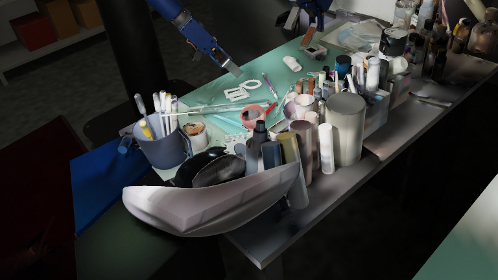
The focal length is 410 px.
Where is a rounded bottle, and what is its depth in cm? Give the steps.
Location: (484, 41)
Edge pixels: (479, 53), (492, 7)
Apparent size = √((492 − 479)² + (53 − 7)²) = 48 px
Real size ≈ 11.5 cm
Distance = focal length × real size ÷ apparent size = 410 × 11.5 ÷ 48 = 98.2 cm
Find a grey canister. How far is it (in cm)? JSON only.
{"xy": [349, 126], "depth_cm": 72.9}
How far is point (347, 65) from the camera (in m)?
0.93
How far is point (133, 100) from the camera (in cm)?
146.6
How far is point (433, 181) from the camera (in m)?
1.31
